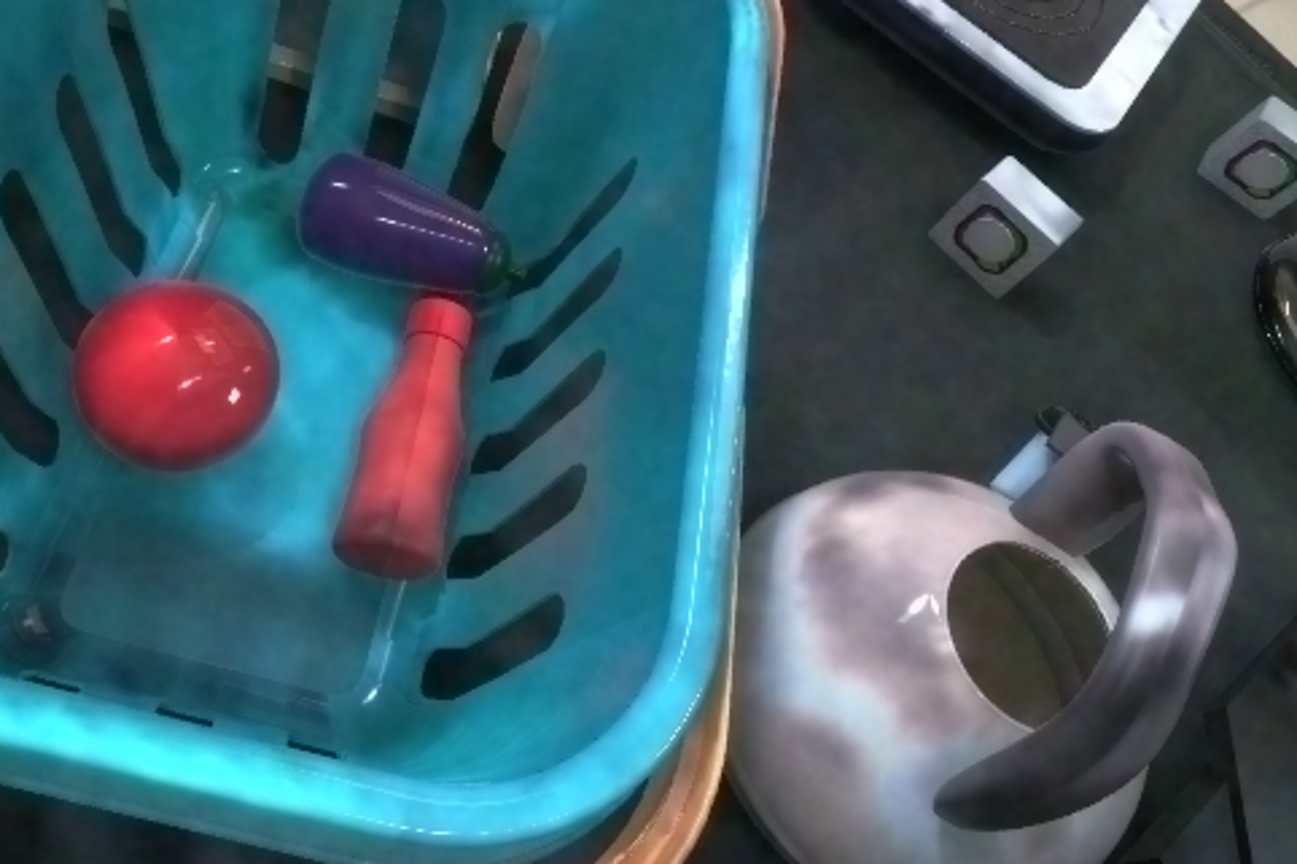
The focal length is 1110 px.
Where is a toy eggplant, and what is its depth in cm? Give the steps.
Pixel: (434, 251)
Opposite edges: (301, 196), (526, 271)
Size in pixels = √((526 - 301)² + (271 - 196)²) = 237 px
True size ≈ 7.3 cm
Depth = focal length × true size / size in pixels = 1110 × 7.3 / 237 = 34.2 cm
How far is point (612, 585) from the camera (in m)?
0.216
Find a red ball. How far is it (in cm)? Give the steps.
Pixel: (205, 383)
Opposite edges: (72, 376), (279, 376)
Size in pixels = 279 - 72 = 207 px
True size ≈ 5.2 cm
Depth = focal length × true size / size in pixels = 1110 × 5.2 / 207 = 27.9 cm
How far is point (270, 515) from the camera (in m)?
0.311
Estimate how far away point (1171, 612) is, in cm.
22.8
